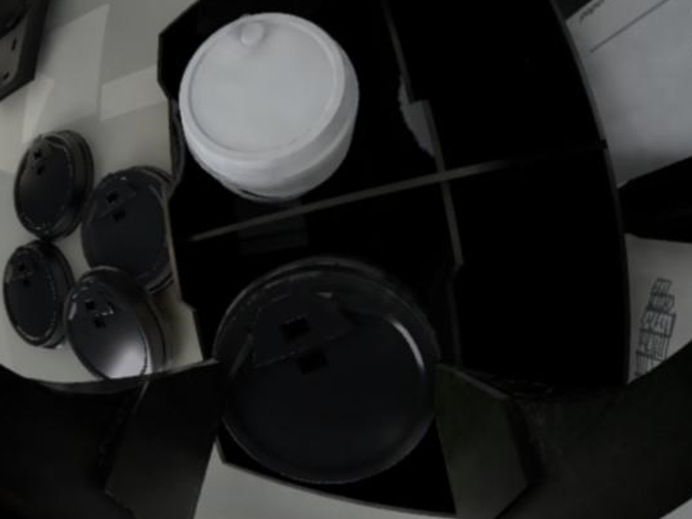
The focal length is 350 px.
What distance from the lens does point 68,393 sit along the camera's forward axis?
1.75 inches

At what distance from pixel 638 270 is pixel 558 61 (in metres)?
0.085

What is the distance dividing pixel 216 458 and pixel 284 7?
0.995 ft

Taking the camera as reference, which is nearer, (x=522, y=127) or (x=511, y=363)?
(x=522, y=127)

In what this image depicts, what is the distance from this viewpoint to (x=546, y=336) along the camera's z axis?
138 millimetres

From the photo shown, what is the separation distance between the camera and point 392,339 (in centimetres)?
11.7

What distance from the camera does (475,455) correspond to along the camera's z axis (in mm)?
75

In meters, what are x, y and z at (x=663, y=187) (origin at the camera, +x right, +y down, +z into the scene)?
(0.179, -0.038, 0.140)

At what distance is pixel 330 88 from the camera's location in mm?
144

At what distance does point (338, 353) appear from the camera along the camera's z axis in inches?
4.61

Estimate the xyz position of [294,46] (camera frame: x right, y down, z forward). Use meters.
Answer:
(-0.024, -0.098, 0.142)

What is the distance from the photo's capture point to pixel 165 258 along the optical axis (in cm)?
19.9

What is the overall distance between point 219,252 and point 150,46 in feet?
0.572

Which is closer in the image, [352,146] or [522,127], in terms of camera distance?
[522,127]

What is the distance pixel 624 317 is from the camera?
8.6cm

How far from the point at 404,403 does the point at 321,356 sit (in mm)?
34
